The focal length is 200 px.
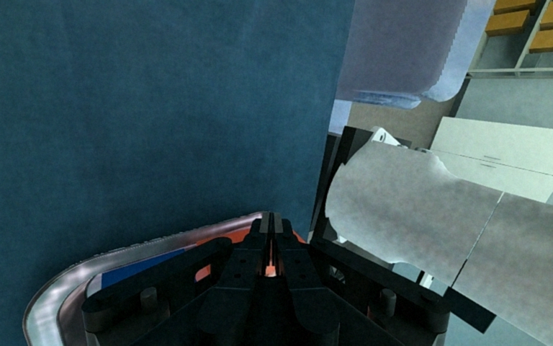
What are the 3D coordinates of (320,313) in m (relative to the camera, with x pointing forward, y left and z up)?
(0.055, -0.012, -0.038)

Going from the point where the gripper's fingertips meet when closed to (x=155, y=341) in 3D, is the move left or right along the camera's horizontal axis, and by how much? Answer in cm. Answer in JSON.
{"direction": "left", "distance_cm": 2.9}

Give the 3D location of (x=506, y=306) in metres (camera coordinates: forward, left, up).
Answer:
(0.160, -0.184, -0.107)

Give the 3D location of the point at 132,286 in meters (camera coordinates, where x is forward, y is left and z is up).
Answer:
(0.073, 0.053, -0.042)

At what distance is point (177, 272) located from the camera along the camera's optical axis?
8.2cm

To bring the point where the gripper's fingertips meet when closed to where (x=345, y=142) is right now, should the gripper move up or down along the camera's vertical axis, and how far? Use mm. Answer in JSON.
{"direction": "up", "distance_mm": 80}

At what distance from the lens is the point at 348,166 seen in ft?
0.833

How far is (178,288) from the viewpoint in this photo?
8.3cm

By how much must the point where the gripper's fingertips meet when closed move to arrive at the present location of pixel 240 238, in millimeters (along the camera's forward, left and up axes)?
(23, 28, -15)

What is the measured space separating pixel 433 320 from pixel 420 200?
16.8cm

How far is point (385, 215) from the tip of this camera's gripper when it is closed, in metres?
0.142

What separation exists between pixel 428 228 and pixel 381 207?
0.044 m

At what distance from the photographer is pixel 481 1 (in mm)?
308

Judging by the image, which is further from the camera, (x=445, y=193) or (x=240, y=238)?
(x=445, y=193)

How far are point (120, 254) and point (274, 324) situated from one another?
0.381 ft

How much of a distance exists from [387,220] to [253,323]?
20.4 cm

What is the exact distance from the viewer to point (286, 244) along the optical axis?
0.105m

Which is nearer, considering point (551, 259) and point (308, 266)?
point (308, 266)

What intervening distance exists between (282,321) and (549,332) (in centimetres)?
22.4

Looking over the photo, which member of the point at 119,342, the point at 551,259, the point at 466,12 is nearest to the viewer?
the point at 119,342

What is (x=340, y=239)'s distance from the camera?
314mm

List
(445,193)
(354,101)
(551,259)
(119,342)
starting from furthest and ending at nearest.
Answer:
(354,101), (445,193), (551,259), (119,342)

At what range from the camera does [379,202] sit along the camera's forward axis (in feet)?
0.738

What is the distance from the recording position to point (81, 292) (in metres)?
0.131

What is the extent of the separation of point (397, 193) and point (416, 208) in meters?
0.022

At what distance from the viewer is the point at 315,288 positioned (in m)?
0.065

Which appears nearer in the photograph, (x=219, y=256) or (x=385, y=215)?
(x=219, y=256)
